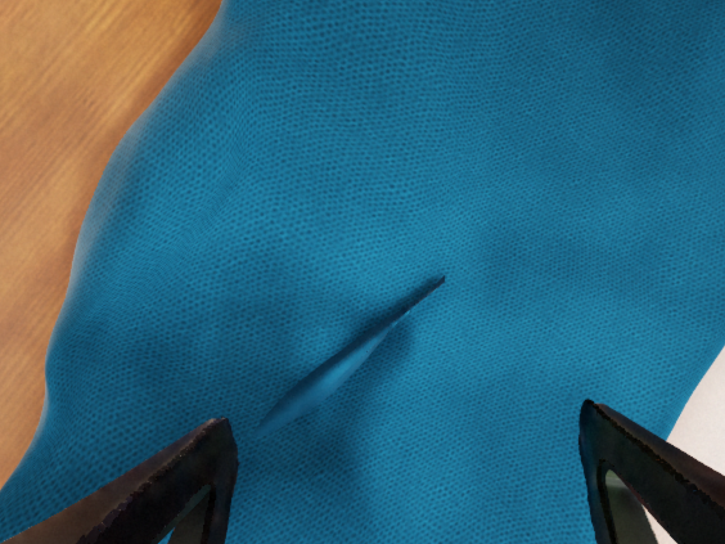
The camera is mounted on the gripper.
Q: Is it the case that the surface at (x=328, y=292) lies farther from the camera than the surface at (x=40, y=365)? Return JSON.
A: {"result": false}
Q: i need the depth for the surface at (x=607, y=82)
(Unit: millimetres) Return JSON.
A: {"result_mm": 146}
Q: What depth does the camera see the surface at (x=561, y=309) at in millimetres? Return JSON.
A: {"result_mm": 135}
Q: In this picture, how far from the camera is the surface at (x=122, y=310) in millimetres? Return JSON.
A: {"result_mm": 127}
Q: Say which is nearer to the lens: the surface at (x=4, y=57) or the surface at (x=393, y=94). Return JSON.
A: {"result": "surface at (x=393, y=94)"}
